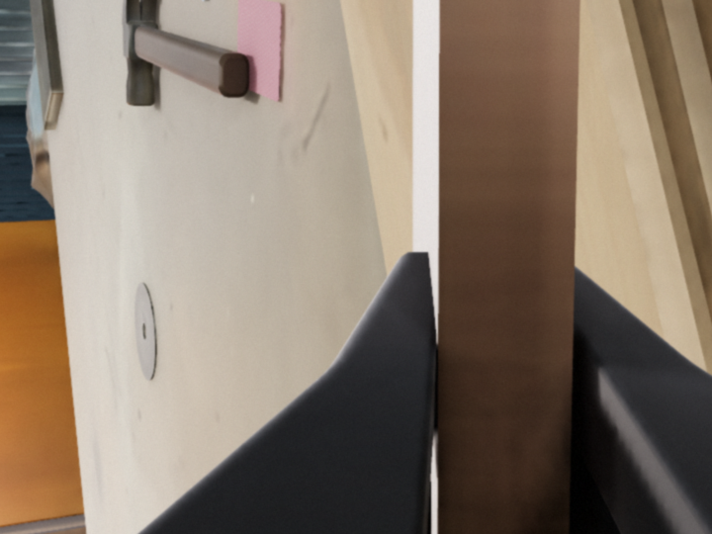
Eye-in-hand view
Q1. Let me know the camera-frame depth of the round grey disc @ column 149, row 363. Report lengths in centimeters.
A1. ~104.0 cm

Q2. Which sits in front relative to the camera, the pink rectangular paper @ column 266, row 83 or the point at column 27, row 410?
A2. the pink rectangular paper @ column 266, row 83

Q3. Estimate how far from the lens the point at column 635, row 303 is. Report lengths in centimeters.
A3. ~26.5 cm

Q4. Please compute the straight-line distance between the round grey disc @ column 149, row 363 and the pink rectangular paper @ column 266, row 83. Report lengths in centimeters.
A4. ~45.9 cm

